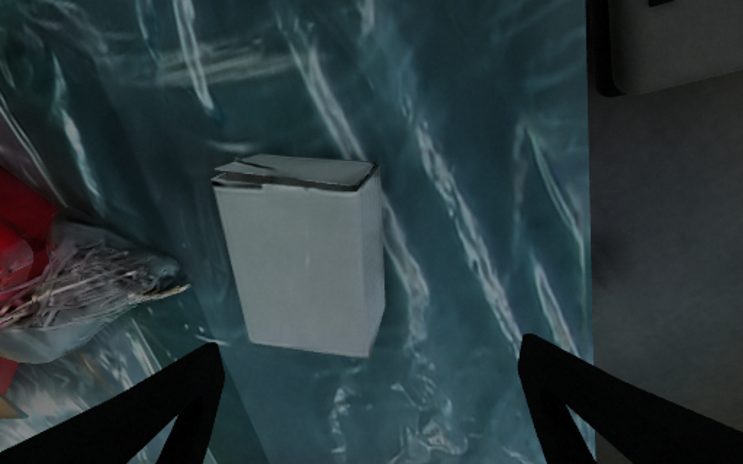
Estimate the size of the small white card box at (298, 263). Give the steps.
Real size ≈ 12.1 cm
Opposite edges: (295, 156), (302, 349)
Size in pixels = √((302 - 295)² + (349 - 156)²) = 193 px
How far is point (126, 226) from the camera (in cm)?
30.9
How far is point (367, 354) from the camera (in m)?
0.237
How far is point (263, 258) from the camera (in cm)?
22.4
